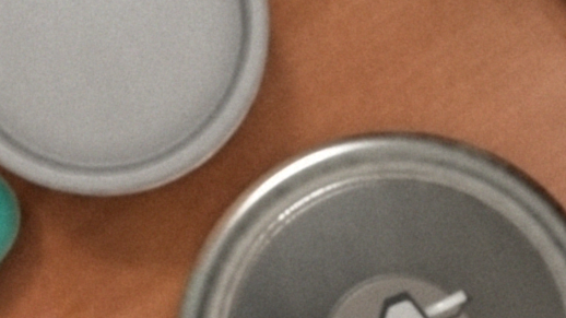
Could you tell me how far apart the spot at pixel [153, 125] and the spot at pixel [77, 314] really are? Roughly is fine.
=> About 0.06 m.
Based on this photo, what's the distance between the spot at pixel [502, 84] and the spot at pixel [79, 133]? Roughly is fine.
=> About 0.10 m.
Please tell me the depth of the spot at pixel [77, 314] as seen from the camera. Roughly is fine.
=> About 0.21 m.
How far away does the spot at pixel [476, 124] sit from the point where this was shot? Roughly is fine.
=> About 0.22 m.
